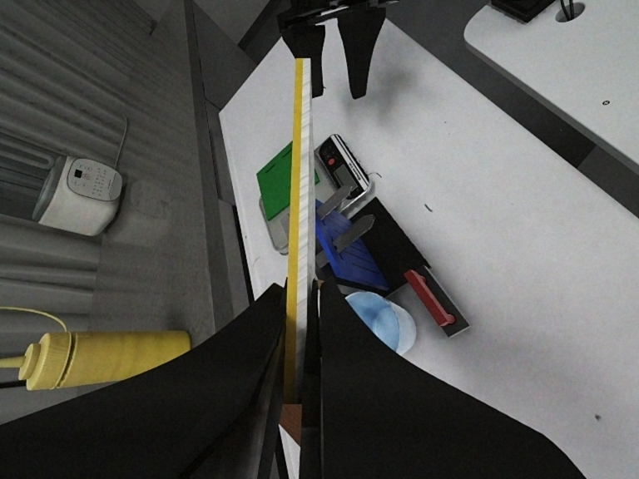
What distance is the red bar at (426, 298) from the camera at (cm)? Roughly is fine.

Roughly 24 centimetres.

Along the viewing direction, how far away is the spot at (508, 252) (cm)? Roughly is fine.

Maybe 27 centimetres.

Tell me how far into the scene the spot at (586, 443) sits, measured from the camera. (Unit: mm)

About 204 millimetres from the camera.

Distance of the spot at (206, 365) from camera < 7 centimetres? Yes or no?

yes

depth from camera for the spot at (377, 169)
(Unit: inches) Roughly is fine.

I'd say 15 inches.

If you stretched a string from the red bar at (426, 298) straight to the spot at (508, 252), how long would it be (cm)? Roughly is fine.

Close to 11 centimetres.

